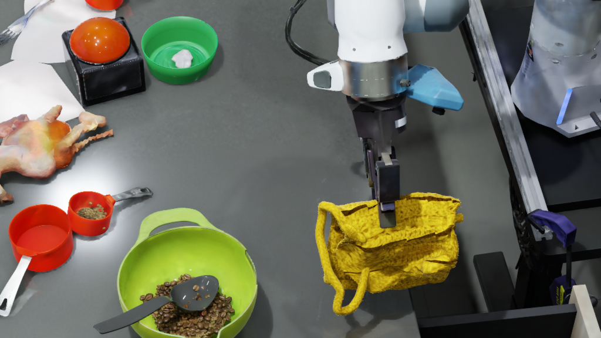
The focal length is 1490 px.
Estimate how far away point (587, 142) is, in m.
2.359
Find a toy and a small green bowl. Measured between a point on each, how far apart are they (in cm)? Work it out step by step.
Toy: at (34, 151), depth ≈ 217.4 cm
Small green bowl: at (161, 64), depth ≈ 236.4 cm
Difference in the image plane ≈ 21.8 cm
Depth difference = 236.4 - 217.4 = 19.0 cm
Straight-line distance = sqrt(difference in the image plane^2 + depth difference^2) = sqrt(21.8^2 + 19.0^2) = 28.9 cm
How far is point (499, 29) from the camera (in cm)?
253.3
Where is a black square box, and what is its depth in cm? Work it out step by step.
Pixel: (107, 74)
Edge pixels: (92, 18), (114, 99)
Apparent span = sqrt((114 - 92)^2 + (99 - 18)^2) = 84 px
True span ≈ 13.1 cm
Depth = focal length * true span / apparent span = 1490 * 13.1 / 84 = 232.4 cm
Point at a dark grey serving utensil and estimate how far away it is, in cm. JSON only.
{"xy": [177, 296], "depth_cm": 202.9}
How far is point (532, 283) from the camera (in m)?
2.730
